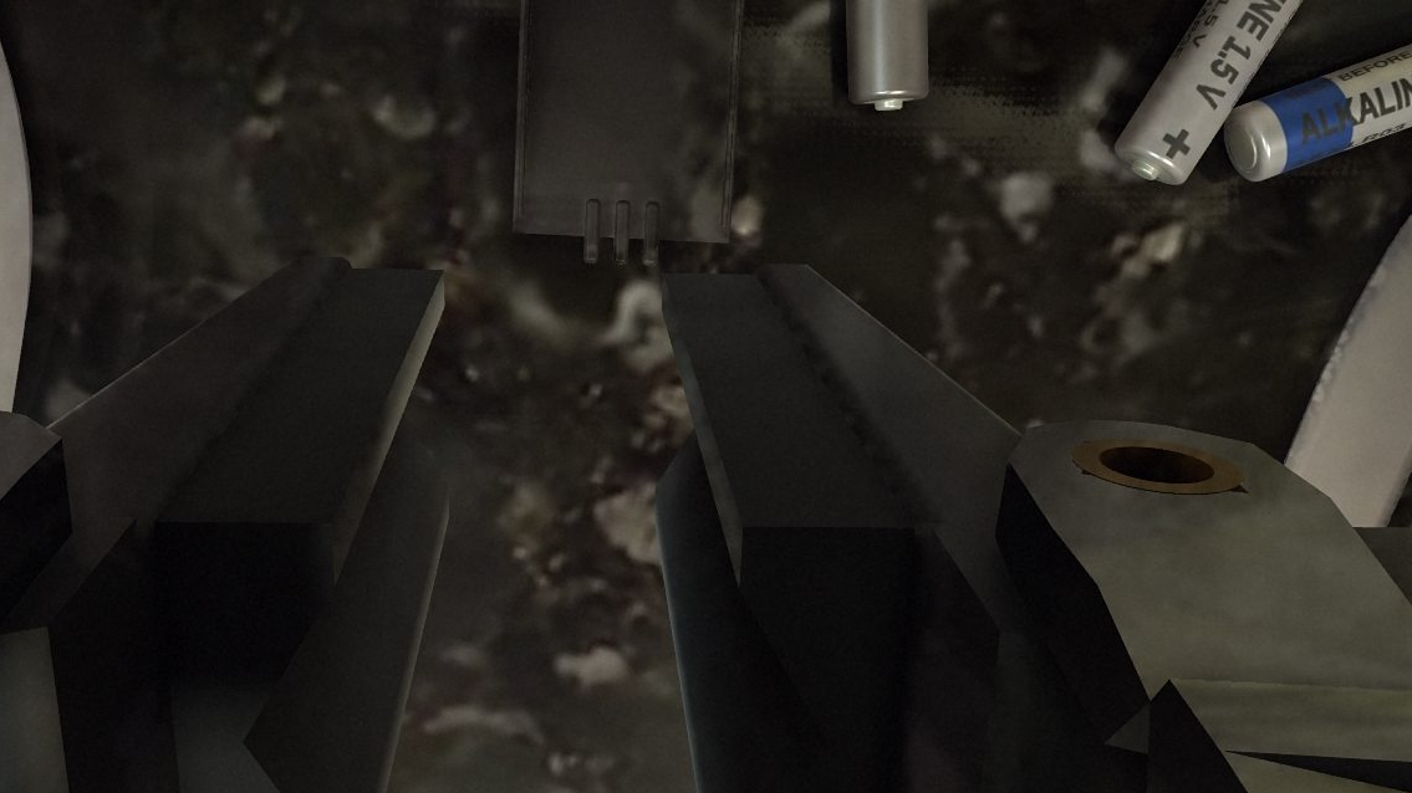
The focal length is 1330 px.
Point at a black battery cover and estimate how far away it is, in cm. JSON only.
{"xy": [622, 118], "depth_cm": 17.8}
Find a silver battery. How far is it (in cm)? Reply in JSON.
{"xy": [873, 64], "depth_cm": 17.0}
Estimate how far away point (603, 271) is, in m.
0.183
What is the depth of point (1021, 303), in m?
0.186
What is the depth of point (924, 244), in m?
0.184
